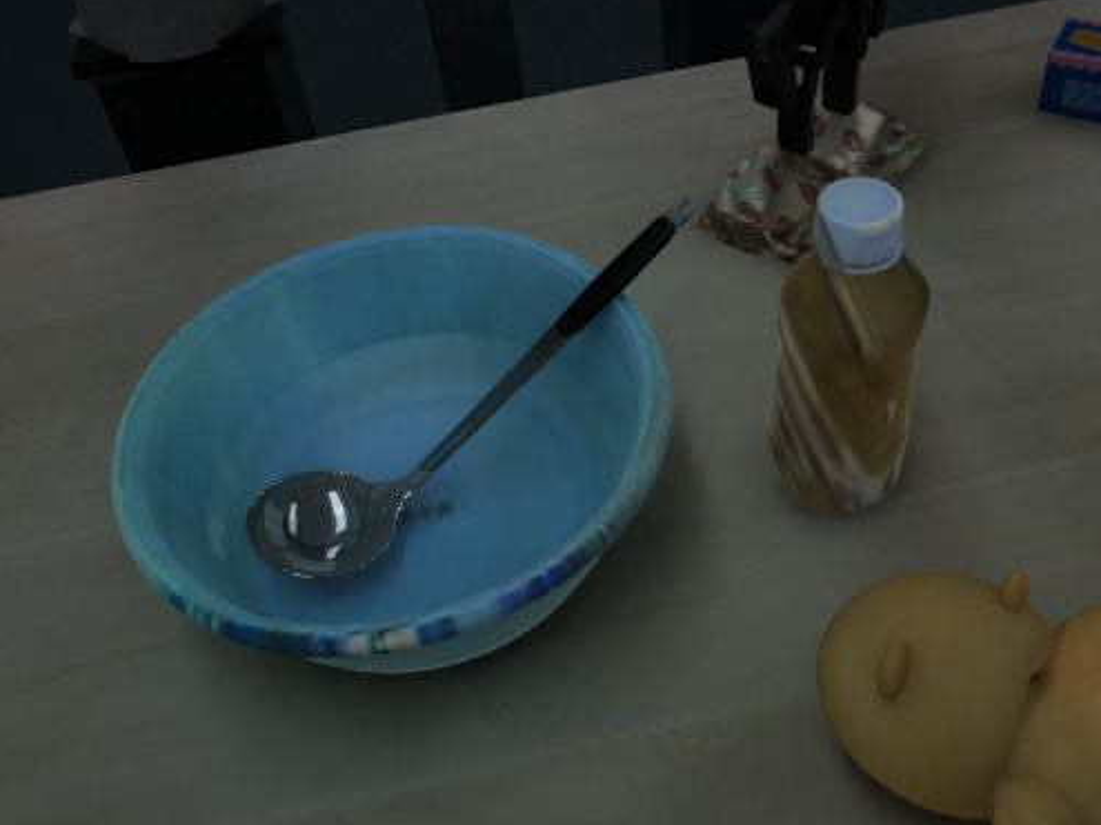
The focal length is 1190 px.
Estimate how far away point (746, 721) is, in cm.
52.6
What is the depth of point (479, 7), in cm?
112.8
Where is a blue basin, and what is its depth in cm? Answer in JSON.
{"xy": [443, 581], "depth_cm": 55.6}
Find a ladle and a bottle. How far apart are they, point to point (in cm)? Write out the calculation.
Ladle: at (568, 325), depth ~ 59.6 cm
Bottle: at (846, 368), depth ~ 52.5 cm
Offset across the image ~ 12.6 cm
Depth offset = 59.6 - 52.5 = 7.1 cm
Straight-line distance = sqrt(offset across the image**2 + depth offset**2) = sqrt(12.6**2 + 7.1**2) = 14.5 cm
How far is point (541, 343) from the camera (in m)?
0.604
